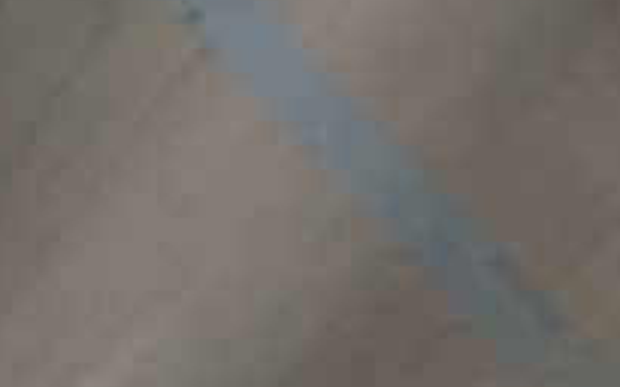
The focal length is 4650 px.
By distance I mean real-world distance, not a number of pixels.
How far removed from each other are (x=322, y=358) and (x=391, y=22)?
89 mm

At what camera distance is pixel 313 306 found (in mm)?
1198

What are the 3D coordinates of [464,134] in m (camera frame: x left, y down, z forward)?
(-0.040, -0.015, 1.200)

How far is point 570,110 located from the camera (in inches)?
47.15

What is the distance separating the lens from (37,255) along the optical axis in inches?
47.53

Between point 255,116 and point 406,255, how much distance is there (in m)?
0.054

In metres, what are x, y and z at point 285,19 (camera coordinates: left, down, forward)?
(0.006, -0.045, 1.209)

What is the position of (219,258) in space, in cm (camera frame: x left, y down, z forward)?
(2.3, 1.7, 120.2)

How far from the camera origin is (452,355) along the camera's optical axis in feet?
3.911

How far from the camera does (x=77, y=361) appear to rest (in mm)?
1202

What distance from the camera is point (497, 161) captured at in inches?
47.16

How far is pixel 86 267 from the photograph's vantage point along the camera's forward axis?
120.5 cm

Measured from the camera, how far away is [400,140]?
1.201 meters

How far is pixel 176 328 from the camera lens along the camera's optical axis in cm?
120.1
